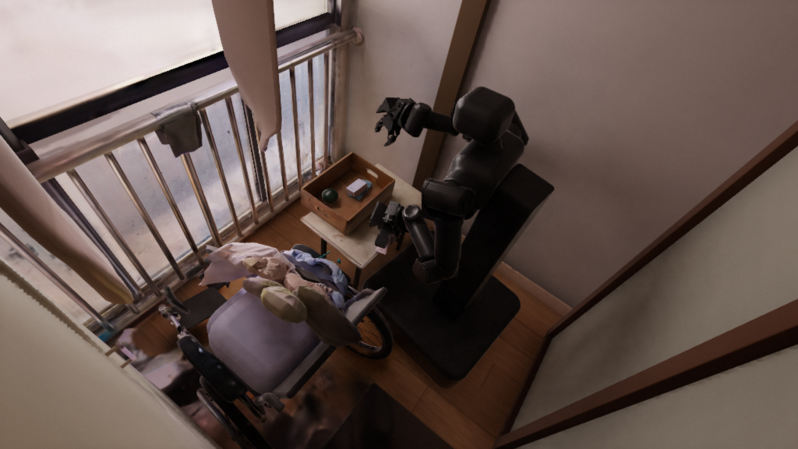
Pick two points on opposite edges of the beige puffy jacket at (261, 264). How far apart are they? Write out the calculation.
Real size ≈ 13.0 cm
Edge pixels: (247, 258), (287, 275)
Apparent size = √((287 - 247)² + (275 - 258)²) = 43 px
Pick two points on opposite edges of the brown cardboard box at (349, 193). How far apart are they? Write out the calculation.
Real size ≈ 29.0 cm
Edge pixels: (327, 168), (369, 215)
Apparent size = √((369 - 327)² + (215 - 168)²) = 63 px
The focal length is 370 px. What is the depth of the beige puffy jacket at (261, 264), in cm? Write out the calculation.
Distance from the camera = focal length × real size / apparent size = 370 × 13.0 / 43 = 111.9 cm
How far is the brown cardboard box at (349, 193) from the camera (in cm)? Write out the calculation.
Distance from the camera = focal length × real size / apparent size = 370 × 29.0 / 63 = 170.3 cm
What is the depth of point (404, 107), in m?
1.553
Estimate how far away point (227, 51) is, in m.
0.959
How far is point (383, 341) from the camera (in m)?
1.564
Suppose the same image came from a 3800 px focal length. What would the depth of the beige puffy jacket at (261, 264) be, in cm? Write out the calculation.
Distance from the camera = focal length × real size / apparent size = 3800 × 13.0 / 43 = 1148.8 cm
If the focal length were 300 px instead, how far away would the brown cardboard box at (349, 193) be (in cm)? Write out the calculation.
Distance from the camera = focal length × real size / apparent size = 300 × 29.0 / 63 = 138.1 cm
